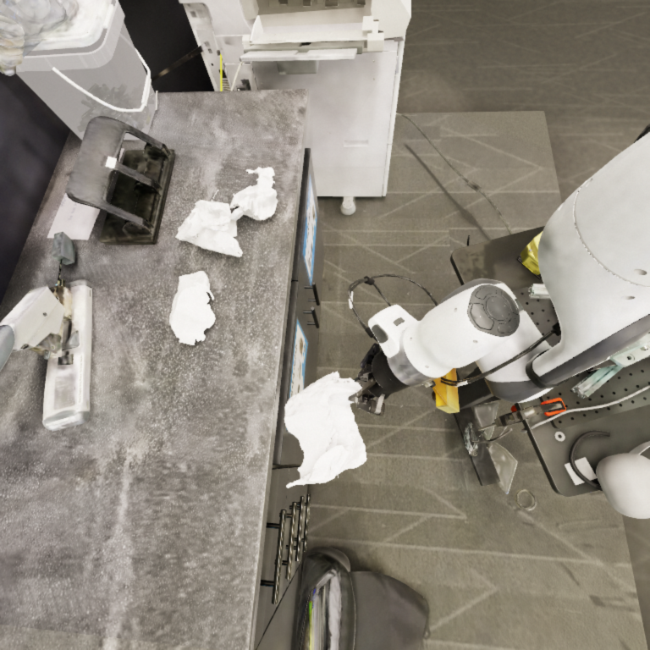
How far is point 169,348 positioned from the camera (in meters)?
0.729

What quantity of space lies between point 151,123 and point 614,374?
1.243m

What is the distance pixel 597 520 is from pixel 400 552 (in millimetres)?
716

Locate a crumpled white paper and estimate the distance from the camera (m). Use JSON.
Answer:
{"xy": [320, 441], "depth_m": 0.701}

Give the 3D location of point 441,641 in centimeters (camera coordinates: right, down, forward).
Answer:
(39.2, 106.5, 122.6)

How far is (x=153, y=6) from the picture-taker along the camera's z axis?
4.336ft

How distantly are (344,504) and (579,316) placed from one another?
1.270 meters

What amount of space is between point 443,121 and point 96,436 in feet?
7.110

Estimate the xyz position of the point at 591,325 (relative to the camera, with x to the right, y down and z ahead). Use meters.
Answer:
(0.245, 0.000, 0.335)

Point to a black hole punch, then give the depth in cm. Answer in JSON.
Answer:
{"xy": [135, 223], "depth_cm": 77.1}

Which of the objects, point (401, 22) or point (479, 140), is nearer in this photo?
point (401, 22)

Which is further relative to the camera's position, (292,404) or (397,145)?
(397,145)

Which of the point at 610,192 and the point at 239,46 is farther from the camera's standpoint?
the point at 239,46

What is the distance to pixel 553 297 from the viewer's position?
0.350m

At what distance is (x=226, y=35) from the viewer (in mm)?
1149

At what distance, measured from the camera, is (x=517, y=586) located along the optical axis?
1.262 m

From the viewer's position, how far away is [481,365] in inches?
20.69

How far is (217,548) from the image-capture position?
599 mm

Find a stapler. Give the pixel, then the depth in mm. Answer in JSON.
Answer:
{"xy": [57, 337], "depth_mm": 691}

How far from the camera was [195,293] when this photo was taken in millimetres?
718
